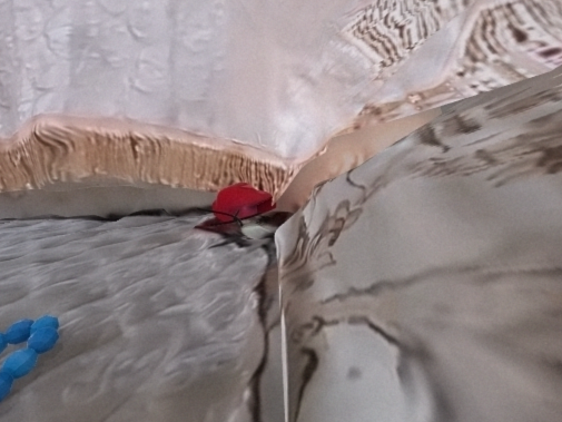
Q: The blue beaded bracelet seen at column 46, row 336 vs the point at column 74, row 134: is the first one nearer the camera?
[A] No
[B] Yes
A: [B] Yes
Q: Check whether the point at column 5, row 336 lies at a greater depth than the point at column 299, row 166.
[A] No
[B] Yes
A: [A] No
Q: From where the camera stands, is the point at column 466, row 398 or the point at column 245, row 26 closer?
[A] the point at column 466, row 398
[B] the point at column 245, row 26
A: [A] the point at column 466, row 398
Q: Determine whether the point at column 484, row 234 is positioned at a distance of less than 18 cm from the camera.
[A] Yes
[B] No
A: [A] Yes
